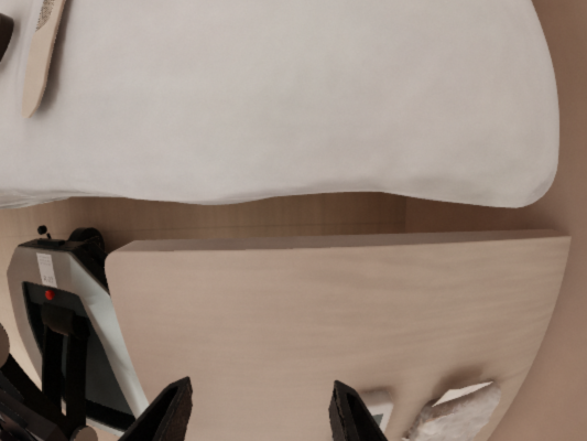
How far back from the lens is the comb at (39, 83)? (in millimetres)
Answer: Its depth is about 89 millimetres.
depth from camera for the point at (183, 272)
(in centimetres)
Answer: I'd estimate 17.8 centimetres.
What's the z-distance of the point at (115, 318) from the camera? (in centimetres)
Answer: Approximately 43.6 centimetres.
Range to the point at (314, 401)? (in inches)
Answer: I'd estimate 8.0 inches.
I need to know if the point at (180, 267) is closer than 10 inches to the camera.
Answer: Yes
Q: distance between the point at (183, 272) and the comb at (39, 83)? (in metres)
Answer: Approximately 0.164 metres.
